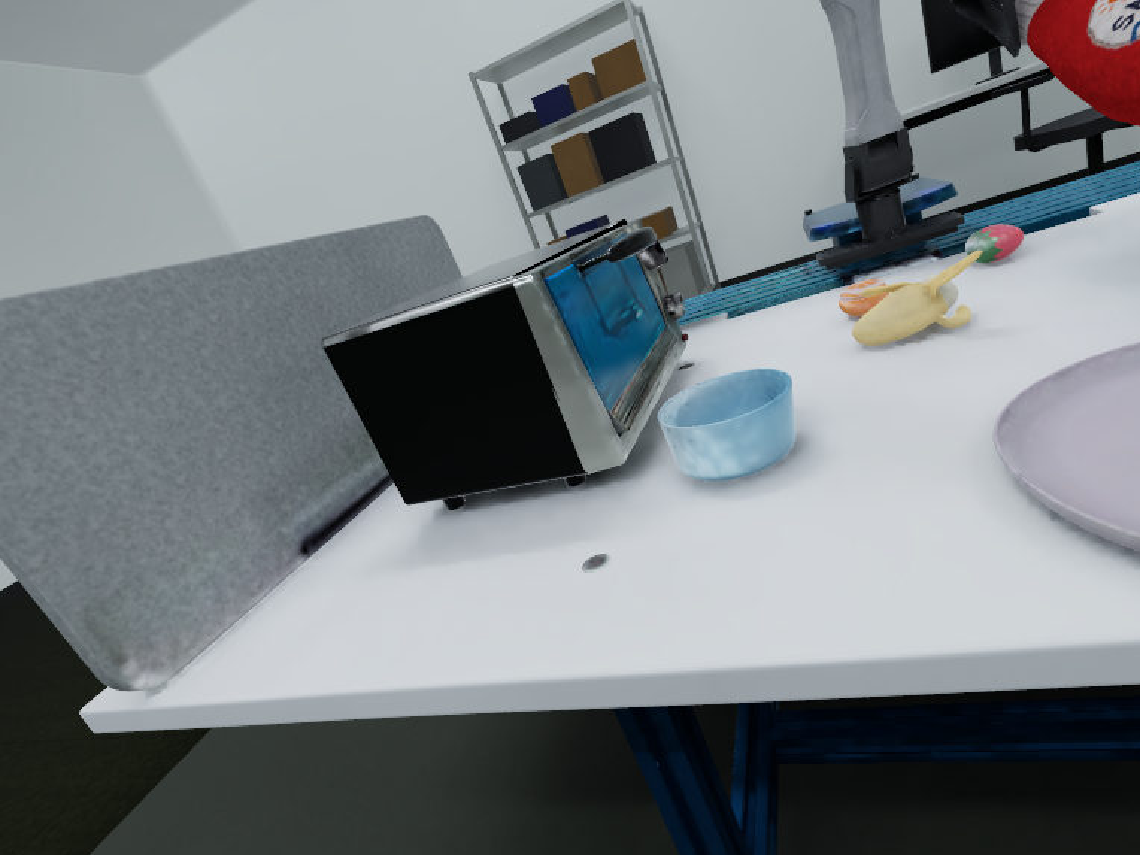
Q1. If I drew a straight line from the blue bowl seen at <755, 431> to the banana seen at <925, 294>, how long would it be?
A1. 0.290 m.

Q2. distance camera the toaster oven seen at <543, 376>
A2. 0.509 m.

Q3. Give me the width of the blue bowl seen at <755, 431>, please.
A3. 0.103 m.

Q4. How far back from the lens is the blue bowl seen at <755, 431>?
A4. 0.457 m.

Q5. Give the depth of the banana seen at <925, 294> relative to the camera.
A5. 0.604 m.

